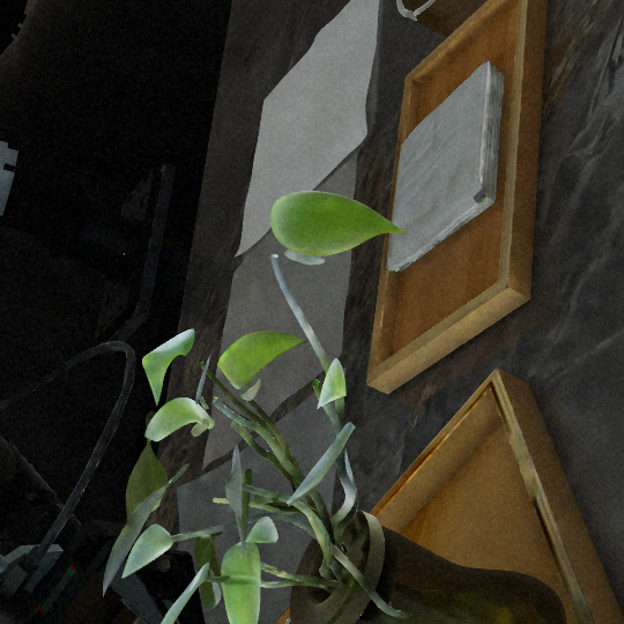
Between the folded napkin at (444, 194) and the potted green plant at (473, 623), the object deeper in the scene is the folded napkin.
The small wooden tray at (466, 304) lies at roughly 35.5 in from the camera.
From the camera, the point at (59, 398) is more distant than the point at (148, 487) by 59.3 in.
The estimated depth of the point at (23, 277) from the camera is 90.4 in.
